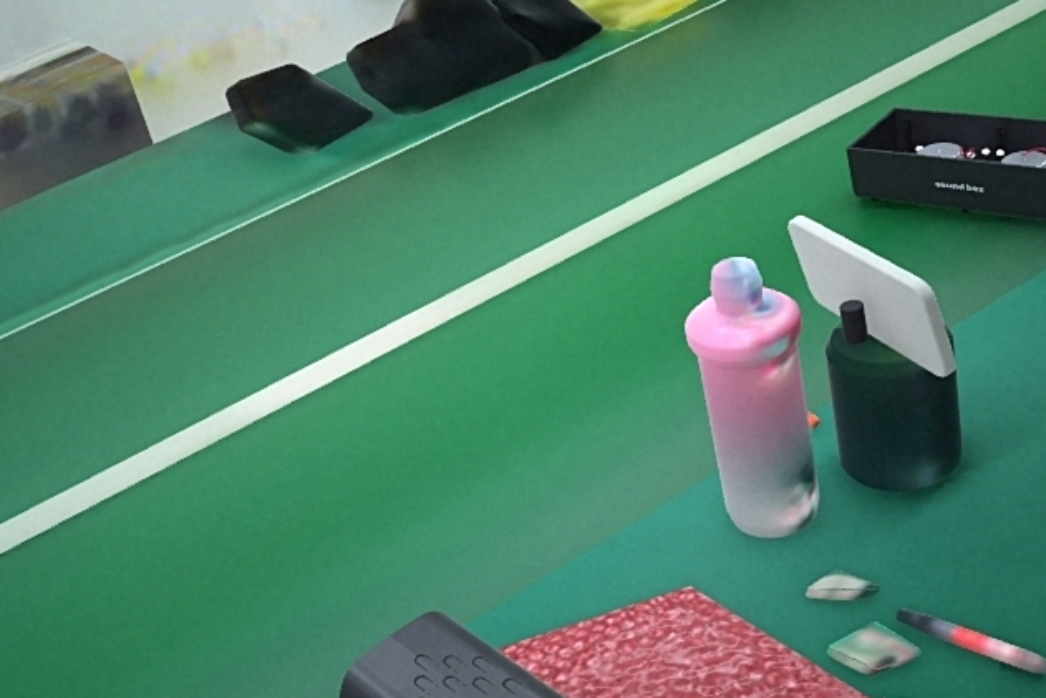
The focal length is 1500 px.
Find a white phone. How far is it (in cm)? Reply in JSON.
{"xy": [861, 297], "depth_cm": 102.0}
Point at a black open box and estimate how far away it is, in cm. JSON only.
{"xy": [973, 150], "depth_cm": 137.3}
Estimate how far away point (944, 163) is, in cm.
135.5
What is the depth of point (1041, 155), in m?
1.351
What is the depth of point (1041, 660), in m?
0.884
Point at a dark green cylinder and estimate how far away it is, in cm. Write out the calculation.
Location: (915, 416)
Opposite edges: (832, 410), (957, 398)
Size in the image = sqrt((957 - 832)^2 + (410 - 398)^2) = 126 px
True size ≈ 8.5 cm
Depth = focal length * true size / size in the image = 1500 * 8.5 / 126 = 101.2 cm
